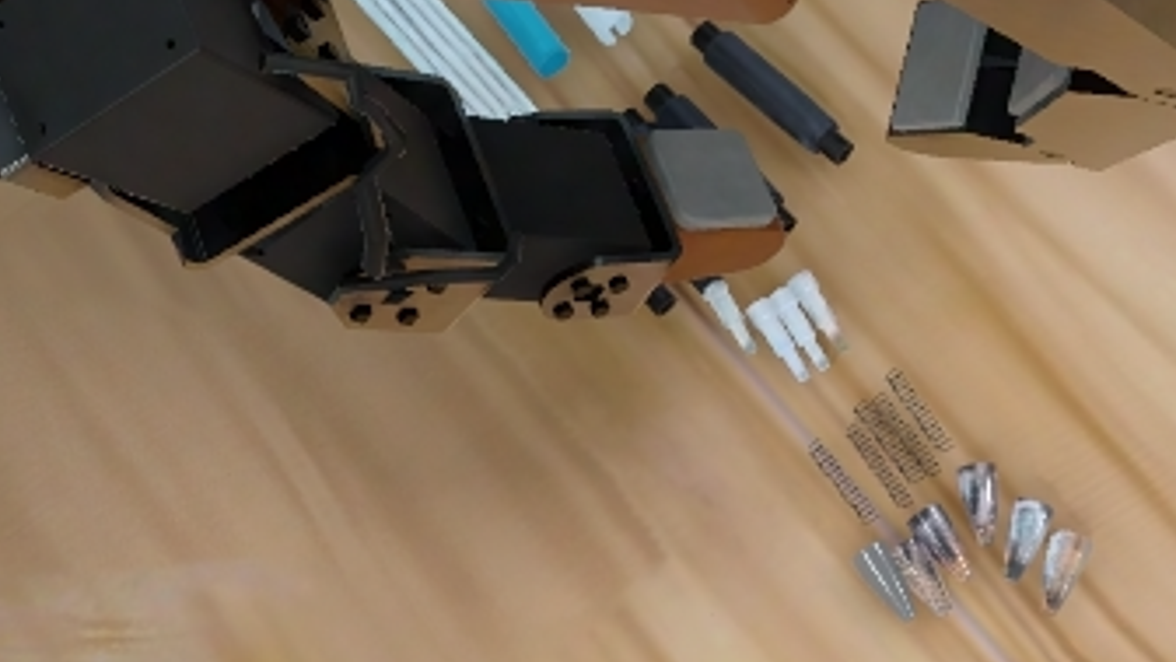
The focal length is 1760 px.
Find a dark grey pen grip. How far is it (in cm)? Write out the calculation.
Pixel: (719, 50)
Endpoints: (696, 30), (848, 157)
Size in pixels = sqrt((848 - 696)^2 + (157 - 30)^2) = 198 px
True size: about 5.0 cm
Depth = focal length * true size / size in pixels = 1760 * 5.0 / 198 = 44.4 cm
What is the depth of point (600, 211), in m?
0.337
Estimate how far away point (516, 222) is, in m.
0.320
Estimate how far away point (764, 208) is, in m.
0.353
